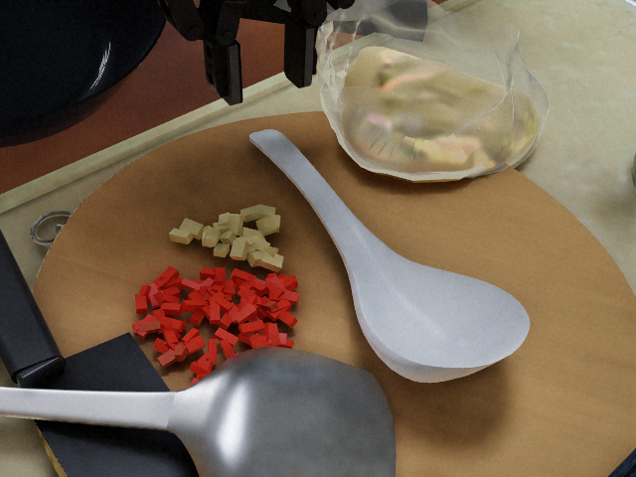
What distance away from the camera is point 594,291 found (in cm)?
43.9

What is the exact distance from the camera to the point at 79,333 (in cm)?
38.2

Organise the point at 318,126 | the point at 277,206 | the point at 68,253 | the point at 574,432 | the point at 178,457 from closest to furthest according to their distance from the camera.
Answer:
1. the point at 178,457
2. the point at 574,432
3. the point at 68,253
4. the point at 277,206
5. the point at 318,126

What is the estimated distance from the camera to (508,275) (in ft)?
1.442

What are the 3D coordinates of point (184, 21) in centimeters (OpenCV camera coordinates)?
(-6.6, -10.7, 38.2)

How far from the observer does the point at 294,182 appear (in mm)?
449

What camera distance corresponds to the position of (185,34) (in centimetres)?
38.7

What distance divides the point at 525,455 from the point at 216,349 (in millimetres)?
156

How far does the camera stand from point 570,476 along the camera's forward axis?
0.362m

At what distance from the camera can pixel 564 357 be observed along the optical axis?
407 millimetres

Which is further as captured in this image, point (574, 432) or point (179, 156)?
point (179, 156)

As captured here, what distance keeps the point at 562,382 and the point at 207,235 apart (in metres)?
0.201

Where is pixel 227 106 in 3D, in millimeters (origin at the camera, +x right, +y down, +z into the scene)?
(-63, -91, 537)

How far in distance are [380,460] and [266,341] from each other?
0.080 metres

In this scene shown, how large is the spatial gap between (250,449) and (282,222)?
0.160 meters

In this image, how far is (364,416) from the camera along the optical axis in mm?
359

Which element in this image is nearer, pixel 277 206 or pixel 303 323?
pixel 303 323
